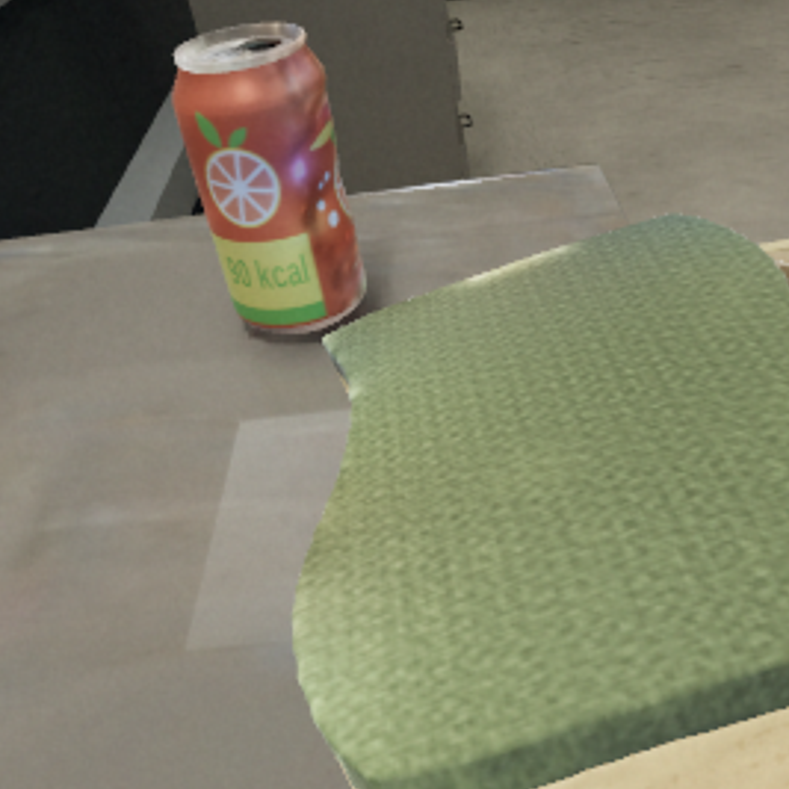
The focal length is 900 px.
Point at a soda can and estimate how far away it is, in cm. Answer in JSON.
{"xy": [273, 101], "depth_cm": 35.6}
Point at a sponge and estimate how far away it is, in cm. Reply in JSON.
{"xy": [657, 687], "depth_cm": 9.0}
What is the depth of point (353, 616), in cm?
11.0
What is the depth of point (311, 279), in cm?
40.5
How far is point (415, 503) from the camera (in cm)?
12.2
